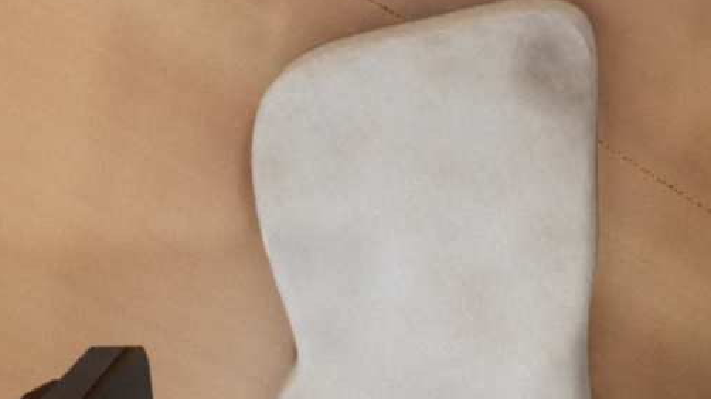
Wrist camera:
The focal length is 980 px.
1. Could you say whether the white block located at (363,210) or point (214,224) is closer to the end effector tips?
the white block
